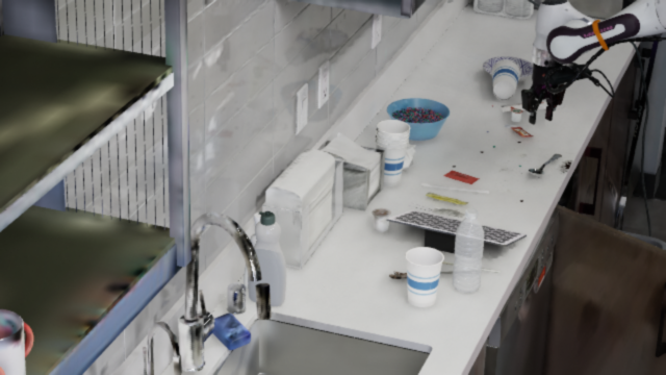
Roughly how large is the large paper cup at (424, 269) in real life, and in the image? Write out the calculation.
Physical size ≈ 13.7 cm
Opposite edges: (424, 247), (424, 307)
Size in the image = 307 - 247 = 60 px
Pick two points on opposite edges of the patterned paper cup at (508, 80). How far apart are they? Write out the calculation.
Physical size ≈ 7.9 cm
Opposite edges: (492, 80), (519, 80)
Size in the image = 519 - 492 = 27 px
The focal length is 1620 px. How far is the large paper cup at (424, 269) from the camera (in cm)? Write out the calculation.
Depth = focal length * physical size / size in the image = 1620 * 13.7 / 60 = 369.9 cm
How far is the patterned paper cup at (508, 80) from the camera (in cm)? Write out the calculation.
Depth = focal length * physical size / size in the image = 1620 * 7.9 / 27 = 474.0 cm
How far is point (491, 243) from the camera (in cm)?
382.3
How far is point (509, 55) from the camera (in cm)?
506.8
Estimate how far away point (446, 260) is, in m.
3.878
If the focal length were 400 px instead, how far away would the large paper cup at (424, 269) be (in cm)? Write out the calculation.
Depth = focal length * physical size / size in the image = 400 * 13.7 / 60 = 91.3 cm
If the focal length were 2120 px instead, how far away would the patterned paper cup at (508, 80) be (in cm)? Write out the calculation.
Depth = focal length * physical size / size in the image = 2120 * 7.9 / 27 = 620.3 cm
